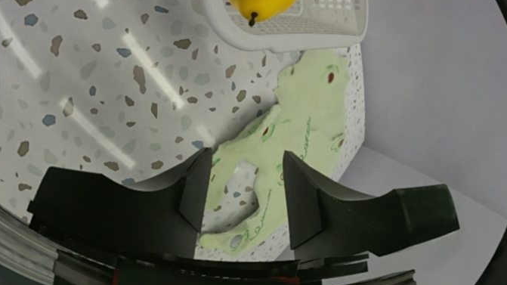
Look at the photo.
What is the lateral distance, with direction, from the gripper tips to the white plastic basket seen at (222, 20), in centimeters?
left: 1.8 cm
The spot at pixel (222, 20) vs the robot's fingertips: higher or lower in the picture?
higher
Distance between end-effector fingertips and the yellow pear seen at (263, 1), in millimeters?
125 mm
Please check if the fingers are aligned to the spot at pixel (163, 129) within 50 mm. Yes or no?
no
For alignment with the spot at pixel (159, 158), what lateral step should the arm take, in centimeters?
left: 10.9 cm
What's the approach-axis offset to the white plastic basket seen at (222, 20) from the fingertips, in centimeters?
4.5 cm
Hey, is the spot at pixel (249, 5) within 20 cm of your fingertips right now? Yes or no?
yes
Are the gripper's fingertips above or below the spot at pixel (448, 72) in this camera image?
below
